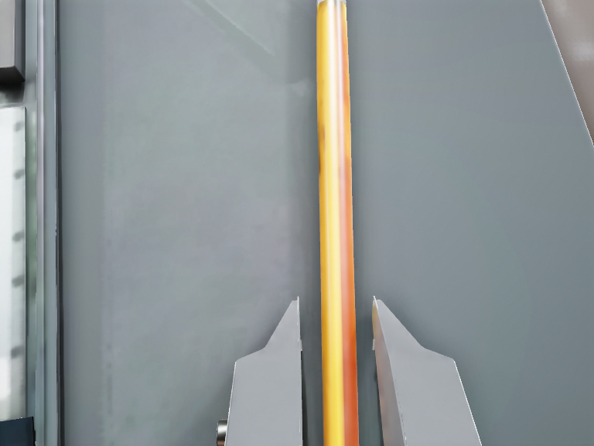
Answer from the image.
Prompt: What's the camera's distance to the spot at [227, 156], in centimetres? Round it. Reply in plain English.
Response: Its depth is about 17 cm.

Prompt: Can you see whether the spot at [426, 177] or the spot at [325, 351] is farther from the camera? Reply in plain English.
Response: The spot at [426, 177] is farther.

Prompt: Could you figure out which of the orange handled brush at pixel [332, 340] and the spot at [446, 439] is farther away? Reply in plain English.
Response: The orange handled brush at pixel [332, 340] sits farther back.

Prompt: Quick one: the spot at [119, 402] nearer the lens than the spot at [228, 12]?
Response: Yes.

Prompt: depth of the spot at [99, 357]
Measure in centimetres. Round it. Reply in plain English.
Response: 15 cm.

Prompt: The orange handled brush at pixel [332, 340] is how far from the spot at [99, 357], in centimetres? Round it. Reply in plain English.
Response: That's roughly 6 cm.

